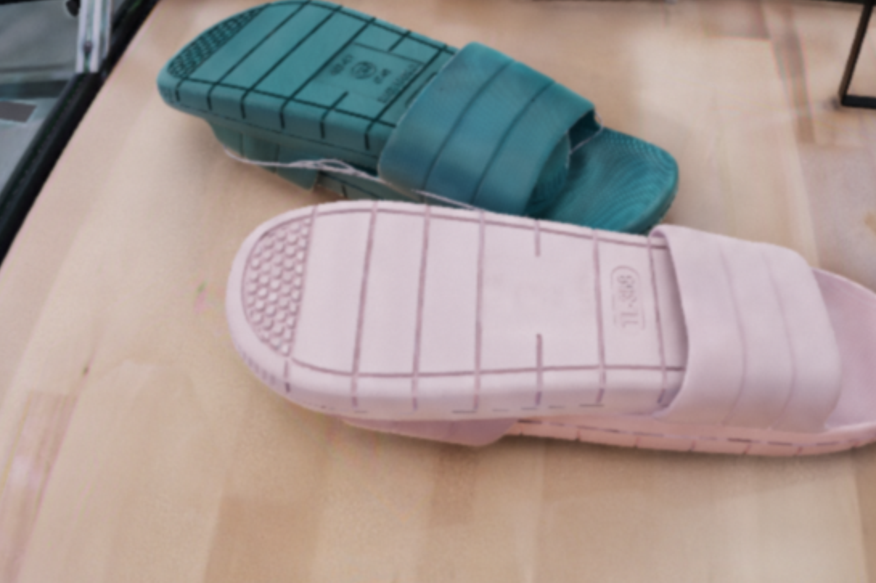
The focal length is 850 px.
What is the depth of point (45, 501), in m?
0.35
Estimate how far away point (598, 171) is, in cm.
46.0
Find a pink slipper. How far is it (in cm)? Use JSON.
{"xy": [764, 392], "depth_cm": 33.1}
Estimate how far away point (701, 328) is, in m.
0.33
